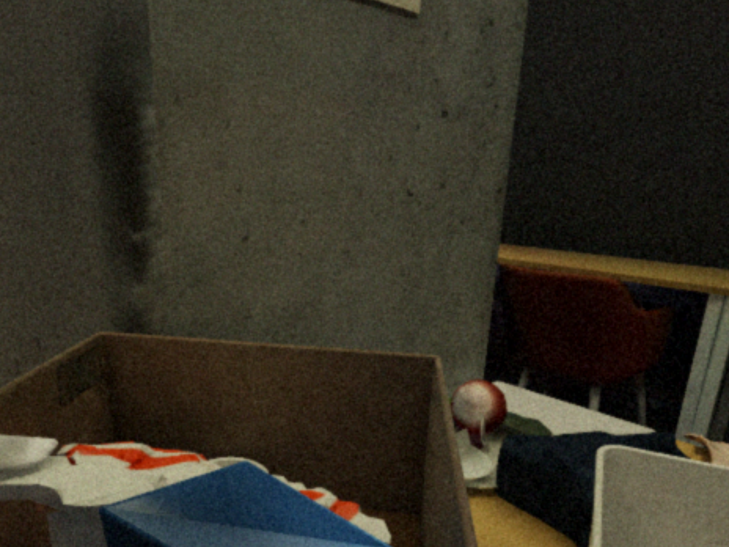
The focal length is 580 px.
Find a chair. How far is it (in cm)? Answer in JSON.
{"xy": [611, 337], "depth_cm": 216.5}
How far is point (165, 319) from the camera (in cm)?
62.7
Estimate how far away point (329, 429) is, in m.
0.61
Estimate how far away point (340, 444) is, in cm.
61.5
